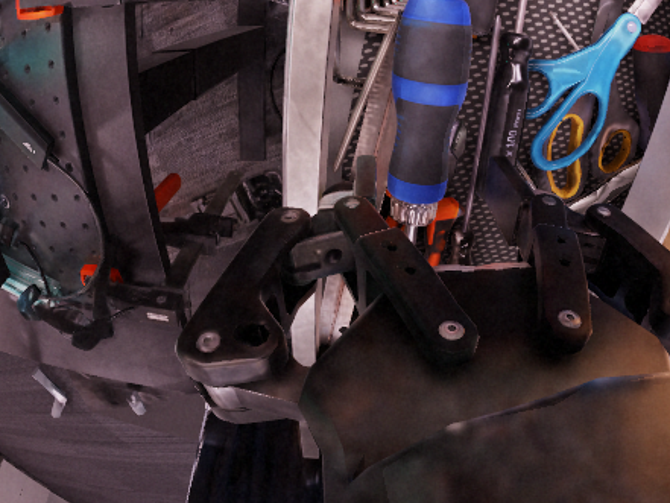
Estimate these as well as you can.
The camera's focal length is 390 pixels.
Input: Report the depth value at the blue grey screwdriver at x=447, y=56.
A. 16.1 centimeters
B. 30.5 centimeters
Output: A
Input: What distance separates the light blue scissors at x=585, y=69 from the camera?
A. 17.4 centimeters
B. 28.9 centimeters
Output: A
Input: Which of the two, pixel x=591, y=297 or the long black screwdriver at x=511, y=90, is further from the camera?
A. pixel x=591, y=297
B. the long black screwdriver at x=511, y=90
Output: B
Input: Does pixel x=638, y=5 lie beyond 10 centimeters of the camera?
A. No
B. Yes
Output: B
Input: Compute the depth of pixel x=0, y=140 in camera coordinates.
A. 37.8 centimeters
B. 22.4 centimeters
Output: B
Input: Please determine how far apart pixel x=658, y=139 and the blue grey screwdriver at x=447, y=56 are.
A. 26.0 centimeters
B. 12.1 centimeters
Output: B
